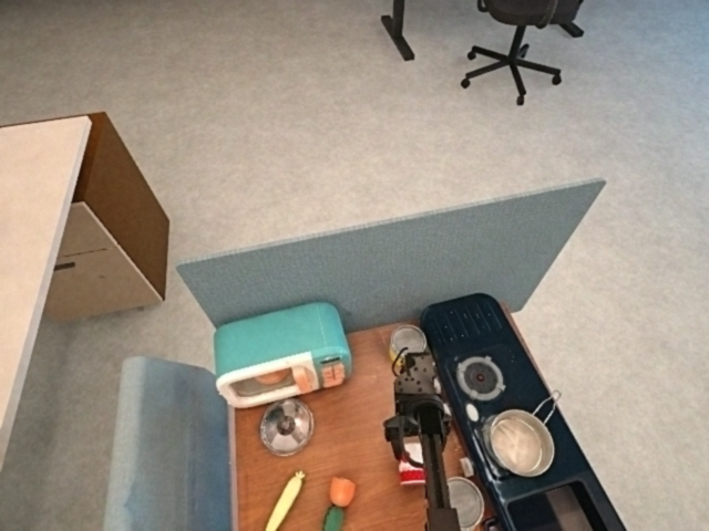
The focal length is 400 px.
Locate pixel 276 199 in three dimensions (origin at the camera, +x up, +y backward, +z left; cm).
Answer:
(33.5, -202.0, 39.7)

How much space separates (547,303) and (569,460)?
43.72 inches

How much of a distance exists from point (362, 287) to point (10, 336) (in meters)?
0.722

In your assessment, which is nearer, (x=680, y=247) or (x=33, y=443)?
(x=33, y=443)

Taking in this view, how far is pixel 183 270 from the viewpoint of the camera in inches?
22.05

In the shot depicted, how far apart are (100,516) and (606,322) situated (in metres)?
1.914

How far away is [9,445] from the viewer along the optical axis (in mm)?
1360

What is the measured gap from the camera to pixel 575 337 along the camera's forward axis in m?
1.552

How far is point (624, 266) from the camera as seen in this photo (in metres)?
1.745

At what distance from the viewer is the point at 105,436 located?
137.1 cm

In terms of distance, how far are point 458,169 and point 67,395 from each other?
2004mm

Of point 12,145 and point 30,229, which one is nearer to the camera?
point 30,229

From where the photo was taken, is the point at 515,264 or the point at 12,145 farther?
the point at 12,145

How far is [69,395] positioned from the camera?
145.6 centimetres

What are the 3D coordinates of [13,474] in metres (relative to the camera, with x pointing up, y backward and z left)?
(-0.688, -1.308, 1.122)

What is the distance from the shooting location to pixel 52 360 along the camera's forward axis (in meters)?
1.537

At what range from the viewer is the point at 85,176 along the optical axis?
1.255 metres

